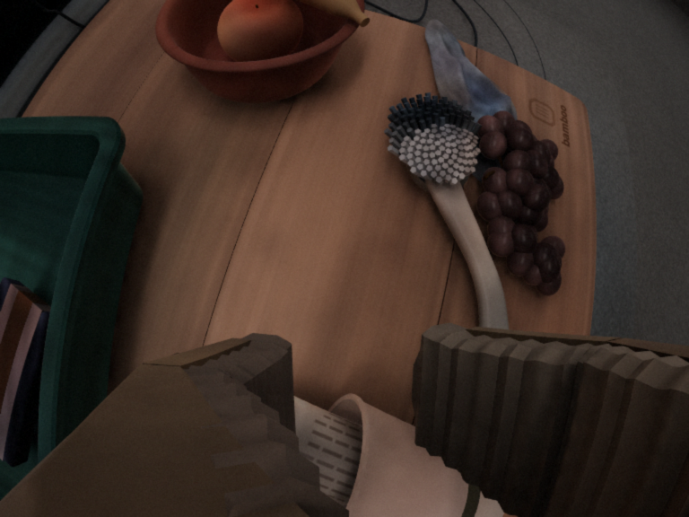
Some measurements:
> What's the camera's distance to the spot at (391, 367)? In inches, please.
8.9
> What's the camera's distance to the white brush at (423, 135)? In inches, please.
8.9
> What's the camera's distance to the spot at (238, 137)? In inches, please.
10.0
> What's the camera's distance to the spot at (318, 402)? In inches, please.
8.5
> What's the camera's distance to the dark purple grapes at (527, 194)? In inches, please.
9.1
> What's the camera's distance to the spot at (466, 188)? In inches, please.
10.4
